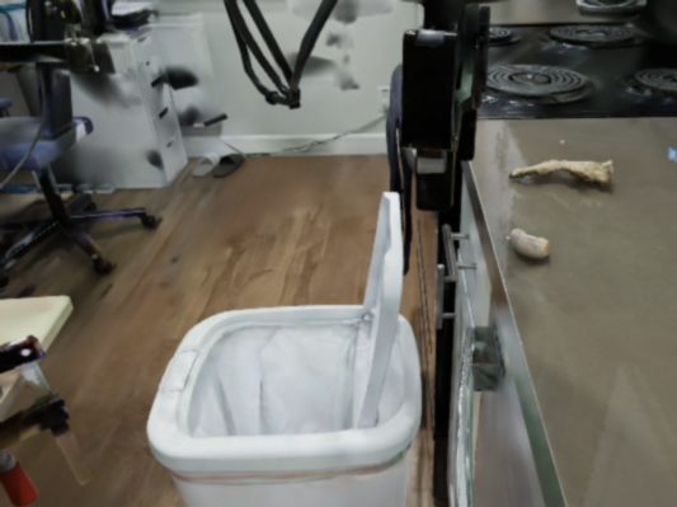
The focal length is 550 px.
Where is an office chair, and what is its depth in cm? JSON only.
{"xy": [53, 95], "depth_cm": 187.9}
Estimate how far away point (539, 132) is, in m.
0.750
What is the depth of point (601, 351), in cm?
38.1
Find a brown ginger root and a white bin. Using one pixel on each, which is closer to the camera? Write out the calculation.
Brown ginger root: pixel (600, 178), depth ≈ 59.0 cm
White bin: pixel (380, 347), depth ≈ 66.9 cm
Comparison: 59.0 < 66.9
Closer: brown ginger root
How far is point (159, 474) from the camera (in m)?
1.362
